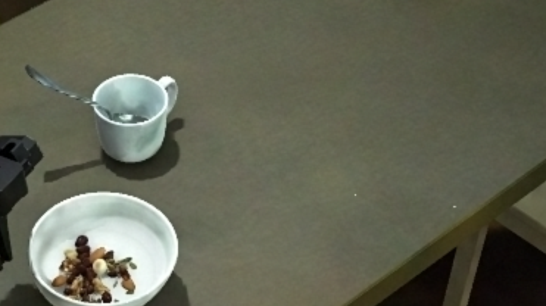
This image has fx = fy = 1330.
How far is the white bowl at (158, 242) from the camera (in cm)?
143.6
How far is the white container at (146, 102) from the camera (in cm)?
163.9
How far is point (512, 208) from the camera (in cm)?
194.5
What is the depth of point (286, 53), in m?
1.752
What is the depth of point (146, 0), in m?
1.837
